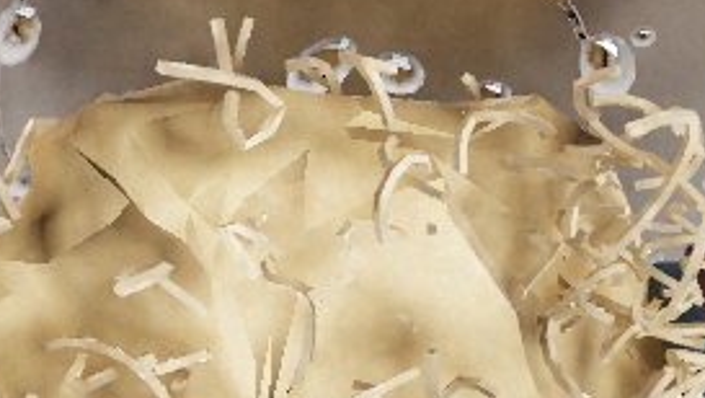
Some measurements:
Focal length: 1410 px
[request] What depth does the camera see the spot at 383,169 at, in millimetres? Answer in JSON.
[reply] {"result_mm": 84}
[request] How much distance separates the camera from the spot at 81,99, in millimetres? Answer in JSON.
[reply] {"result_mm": 139}
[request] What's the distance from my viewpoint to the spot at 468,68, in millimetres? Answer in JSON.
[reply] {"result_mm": 137}
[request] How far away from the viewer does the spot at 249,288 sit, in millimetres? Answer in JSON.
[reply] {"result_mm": 87}
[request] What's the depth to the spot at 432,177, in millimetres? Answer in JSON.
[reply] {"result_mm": 82}
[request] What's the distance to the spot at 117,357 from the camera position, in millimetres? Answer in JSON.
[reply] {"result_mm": 89}
